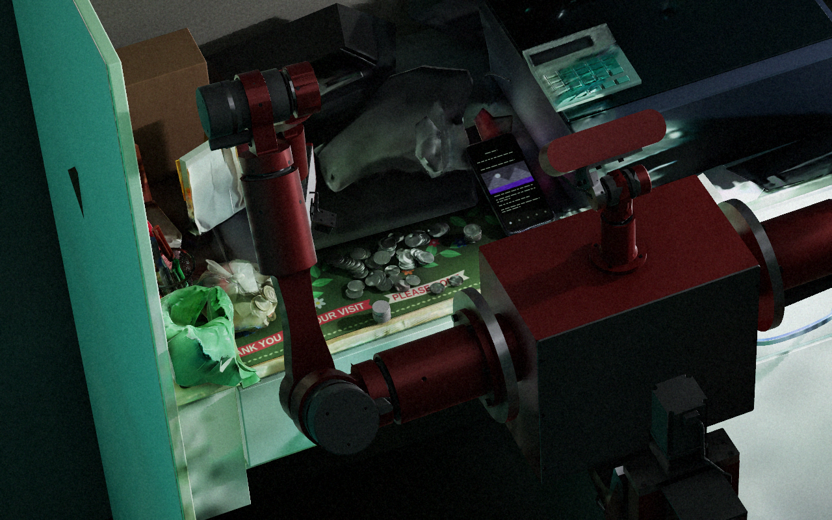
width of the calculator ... 0.14 meters
